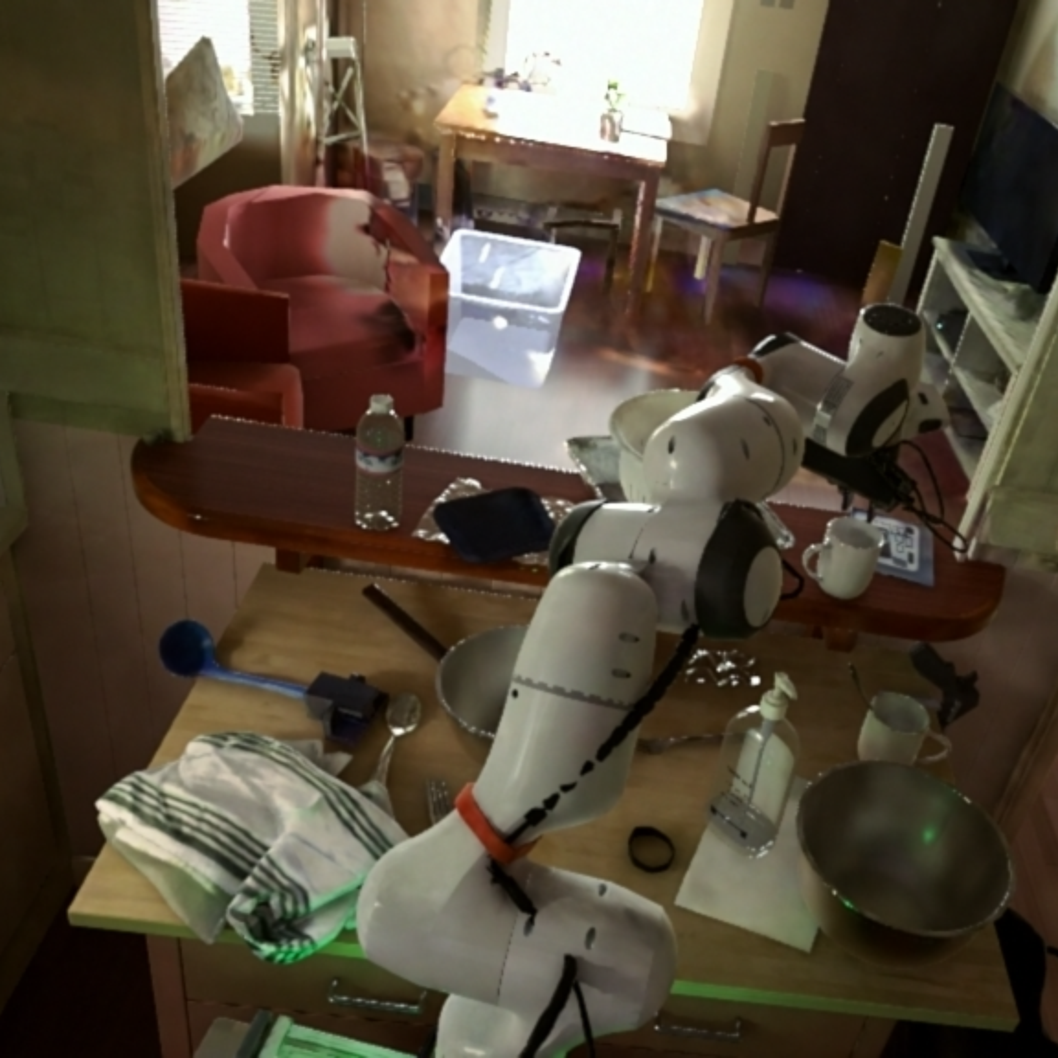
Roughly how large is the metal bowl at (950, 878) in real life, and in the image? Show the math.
Actual size ~ 25.0 cm
Edge pixels: (813, 779), (973, 939)
Apparent size = sqrt((973 - 813)**2 + (939 - 779)**2) = 226 px
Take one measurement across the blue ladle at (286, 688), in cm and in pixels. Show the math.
Actual size ~ 31.1 cm
Edge pixels: (158, 647), (377, 718)
Apparent size = sqrt((377 - 158)**2 + (718 - 647)**2) = 230 px
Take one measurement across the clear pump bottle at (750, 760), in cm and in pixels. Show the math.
Actual size ~ 9.6 cm
Edge pixels: (720, 752), (795, 773)
Apparent size = sqrt((795 - 720)**2 + (773 - 752)**2) = 78 px
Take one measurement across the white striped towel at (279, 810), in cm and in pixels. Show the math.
Actual size ~ 26.4 cm
Edge pixels: (176, 914), (339, 751)
Apparent size = sqrt((339 - 176)**2 + (914 - 751)**2) = 231 px
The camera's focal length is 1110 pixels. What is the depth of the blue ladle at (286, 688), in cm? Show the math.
Distance = focal length * actual size / apparent size = 1110 * 31.1 / 230 = 150.1 cm
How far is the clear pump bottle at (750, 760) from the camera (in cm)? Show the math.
Distance = focal length * actual size / apparent size = 1110 * 9.6 / 78 = 136.6 cm
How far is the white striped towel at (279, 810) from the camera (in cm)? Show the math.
Distance = focal length * actual size / apparent size = 1110 * 26.4 / 231 = 126.9 cm
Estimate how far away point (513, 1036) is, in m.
0.875
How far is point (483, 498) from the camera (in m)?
1.640
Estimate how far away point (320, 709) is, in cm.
144.7
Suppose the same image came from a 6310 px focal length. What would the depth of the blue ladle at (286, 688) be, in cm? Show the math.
Distance = focal length * actual size / apparent size = 6310 * 31.1 / 230 = 853.2 cm
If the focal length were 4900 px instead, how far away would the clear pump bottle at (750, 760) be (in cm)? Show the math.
Distance = focal length * actual size / apparent size = 4900 * 9.6 / 78 = 603.1 cm
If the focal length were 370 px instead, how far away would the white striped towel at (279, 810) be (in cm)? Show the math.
Distance = focal length * actual size / apparent size = 370 * 26.4 / 231 = 42.3 cm
